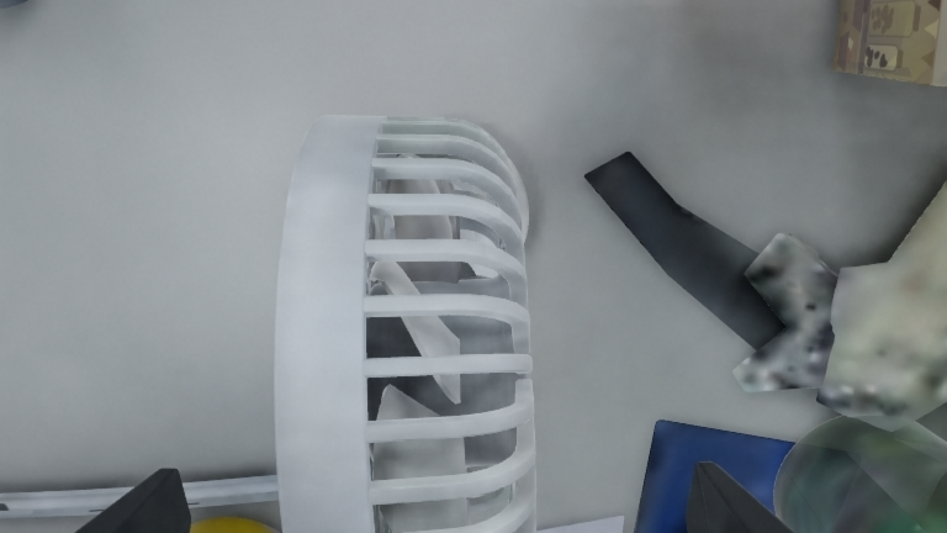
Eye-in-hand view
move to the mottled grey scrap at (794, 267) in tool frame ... right by 139 millimeters; down by 59 millimeters; forward by 176 millimeters
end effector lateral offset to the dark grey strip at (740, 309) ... right by 120 millimeters
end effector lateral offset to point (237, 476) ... left by 100 millimeters
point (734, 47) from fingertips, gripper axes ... right by 108 millimeters; up by 23 millimeters; forward by 205 millimeters
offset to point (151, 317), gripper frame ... left by 131 millimeters; down by 83 millimeters; forward by 175 millimeters
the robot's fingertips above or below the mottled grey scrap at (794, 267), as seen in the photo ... below
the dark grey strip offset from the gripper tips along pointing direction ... 175 millimeters
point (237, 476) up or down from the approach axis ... down
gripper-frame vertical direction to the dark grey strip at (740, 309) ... down
